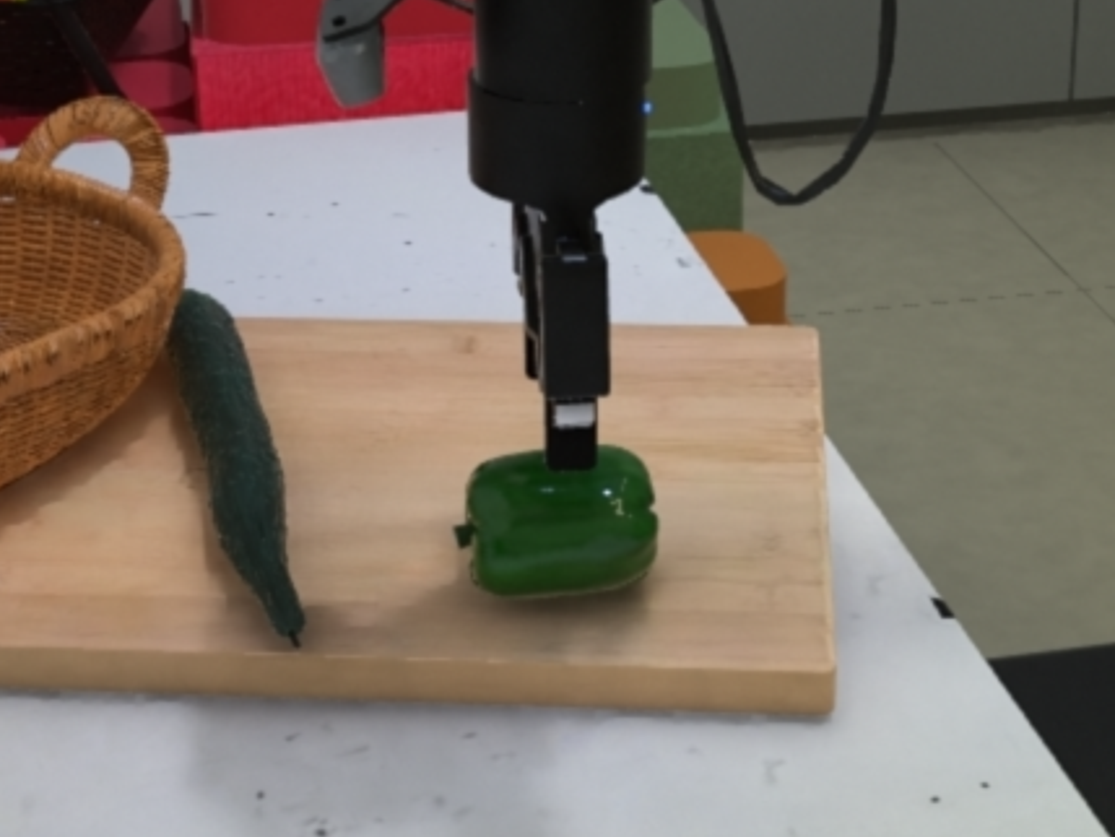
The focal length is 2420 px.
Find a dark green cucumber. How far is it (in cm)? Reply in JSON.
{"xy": [232, 396], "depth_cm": 119.3}
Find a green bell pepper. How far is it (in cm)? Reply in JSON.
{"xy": [578, 526], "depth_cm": 104.2}
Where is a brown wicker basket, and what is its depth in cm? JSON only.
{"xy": [45, 287], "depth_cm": 135.6}
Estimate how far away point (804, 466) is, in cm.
118.7
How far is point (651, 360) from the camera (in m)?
1.308
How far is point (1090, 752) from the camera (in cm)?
159.7
